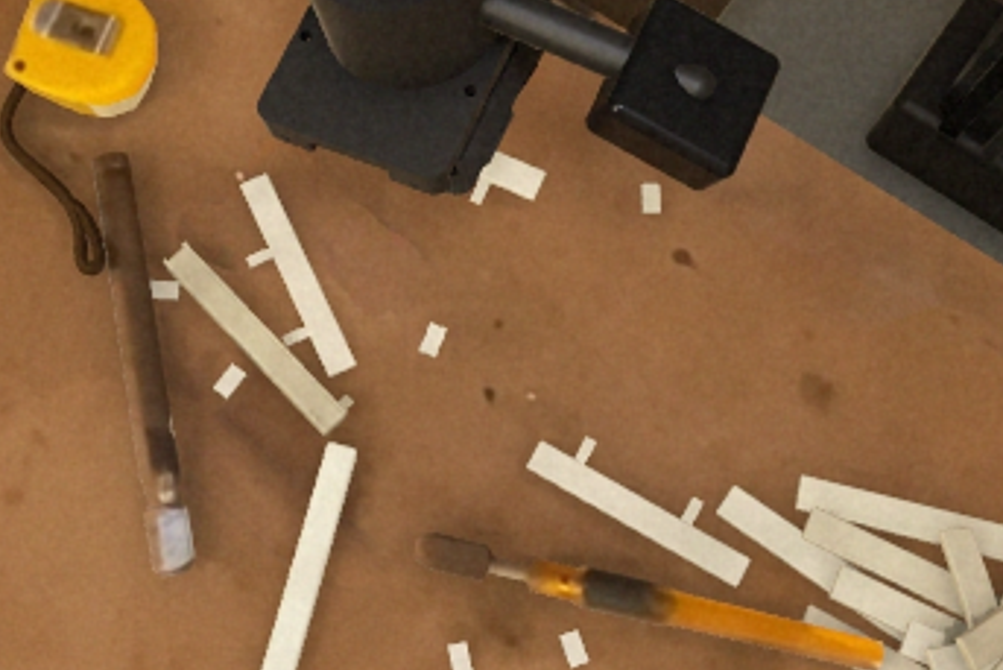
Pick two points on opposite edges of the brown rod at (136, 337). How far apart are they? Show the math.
Real span: about 16.6 cm
Endpoints: (106, 152), (176, 576)
Span in pixels = sqrt((176 - 106)^2 + (576 - 152)^2) = 430 px
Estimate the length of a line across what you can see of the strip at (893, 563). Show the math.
Real span: about 5.8 cm
Endpoints: (807, 520), (958, 596)
Span in pixels = sqrt((958 - 807)^2 + (596 - 520)^2) = 169 px
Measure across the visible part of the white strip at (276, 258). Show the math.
Real span: about 8.6 cm
Endpoints: (241, 184), (332, 377)
Span in pixels = sqrt((332 - 241)^2 + (377 - 184)^2) = 213 px
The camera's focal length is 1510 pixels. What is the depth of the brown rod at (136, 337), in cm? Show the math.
Depth = focal length * real span / span in pixels = 1510 * 16.6 / 430 = 58.3 cm
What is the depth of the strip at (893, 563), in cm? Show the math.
Depth = focal length * real span / span in pixels = 1510 * 5.8 / 169 = 51.8 cm
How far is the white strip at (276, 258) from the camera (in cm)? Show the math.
Depth = focal length * real span / span in pixels = 1510 * 8.6 / 213 = 61.0 cm
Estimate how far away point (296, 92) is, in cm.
46.6
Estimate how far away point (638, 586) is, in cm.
53.6
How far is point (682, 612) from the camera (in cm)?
53.3
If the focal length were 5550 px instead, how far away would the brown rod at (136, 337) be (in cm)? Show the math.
Depth = focal length * real span / span in pixels = 5550 * 16.6 / 430 = 214.3 cm
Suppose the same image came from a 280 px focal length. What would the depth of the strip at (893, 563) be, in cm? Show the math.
Depth = focal length * real span / span in pixels = 280 * 5.8 / 169 = 9.6 cm
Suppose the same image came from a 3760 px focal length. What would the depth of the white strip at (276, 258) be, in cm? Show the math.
Depth = focal length * real span / span in pixels = 3760 * 8.6 / 213 = 151.8 cm
